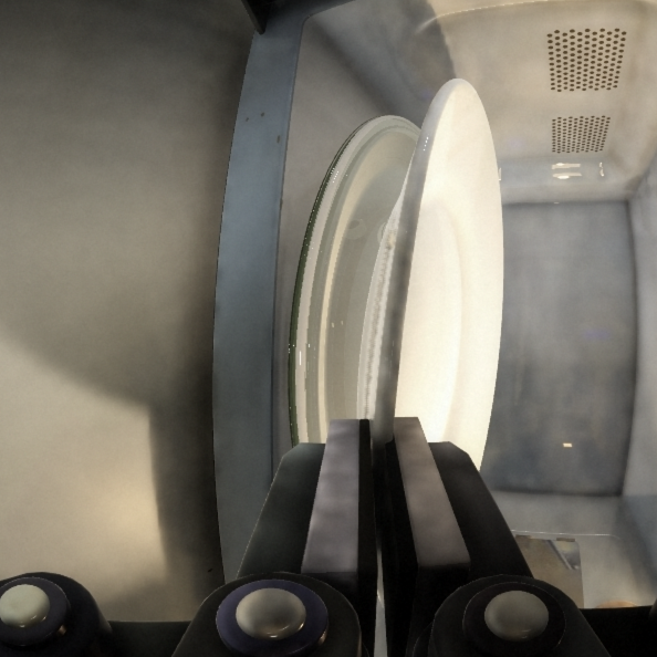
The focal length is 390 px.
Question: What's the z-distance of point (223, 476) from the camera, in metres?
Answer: Approximately 0.133m.

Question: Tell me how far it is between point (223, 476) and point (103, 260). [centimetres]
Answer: About 8.6cm apart.

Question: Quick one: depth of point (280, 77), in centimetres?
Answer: Looks like 12.7cm.

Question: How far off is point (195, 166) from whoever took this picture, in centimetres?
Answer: It's about 14.0cm away.

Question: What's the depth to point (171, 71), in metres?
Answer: The depth is 0.122m.

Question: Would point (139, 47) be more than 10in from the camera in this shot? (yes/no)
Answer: No.

